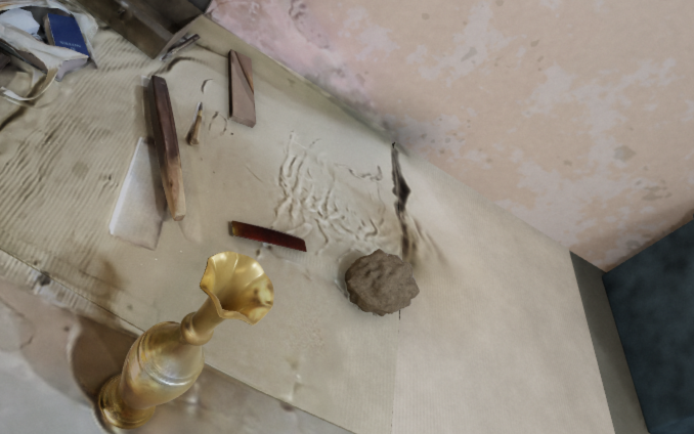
Q1. What depth does the camera see the white cloth bag at pixel 72,62 at? [centimetres]
A1. Roughly 103.2 centimeters.

Q2. What depth does the camera see the brass vase at pixel 179,357 at? [centimetres]
A2. Roughly 68.2 centimeters.

Q3. What depth does the camera see the long wooden block at pixel 161,102 at? [centimetres]
A3. Roughly 107.3 centimeters.

Q4. What depth does the camera see the surface at 276,423 at? [centimetres]
A4. Roughly 91.3 centimeters.

